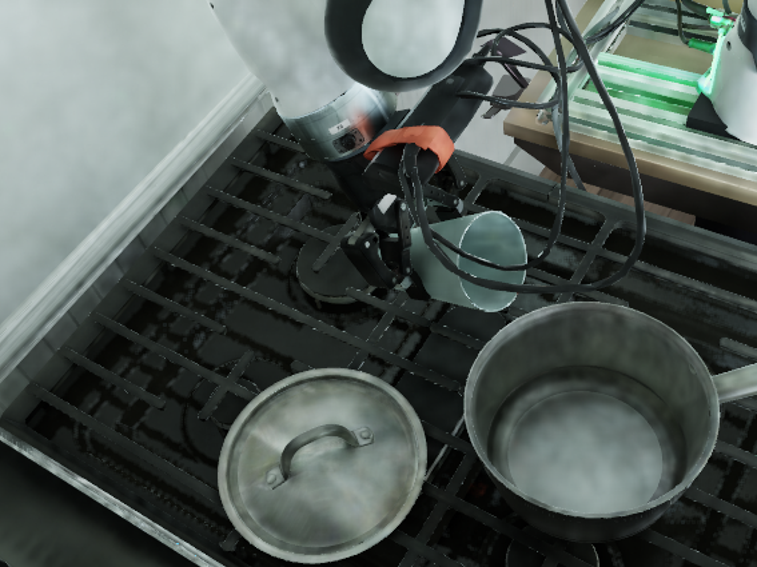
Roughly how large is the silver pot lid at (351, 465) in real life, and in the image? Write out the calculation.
Actual size ≈ 19.5 cm
Edge pixels: (218, 465), (426, 465)
Size in the image = 426 - 218 = 208 px
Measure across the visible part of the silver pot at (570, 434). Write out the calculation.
Actual size ≈ 16.6 cm
Edge pixels: (640, 530), (666, 325)
Size in the image = sqrt((666 - 640)^2 + (530 - 325)^2) = 207 px
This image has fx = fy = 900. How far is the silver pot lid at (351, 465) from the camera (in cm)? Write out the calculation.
Depth = focal length * actual size / size in the image = 900 * 19.5 / 208 = 84.4 cm
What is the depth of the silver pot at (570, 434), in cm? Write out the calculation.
Depth = focal length * actual size / size in the image = 900 * 16.6 / 207 = 72.2 cm
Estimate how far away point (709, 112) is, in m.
1.039
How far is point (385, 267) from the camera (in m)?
0.777
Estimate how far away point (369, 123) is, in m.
0.703
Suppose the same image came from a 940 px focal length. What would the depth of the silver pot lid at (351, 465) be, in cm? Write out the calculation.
Depth = focal length * actual size / size in the image = 940 * 19.5 / 208 = 88.1 cm
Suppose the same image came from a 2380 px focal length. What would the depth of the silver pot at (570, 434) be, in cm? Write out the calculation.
Depth = focal length * actual size / size in the image = 2380 * 16.6 / 207 = 190.9 cm
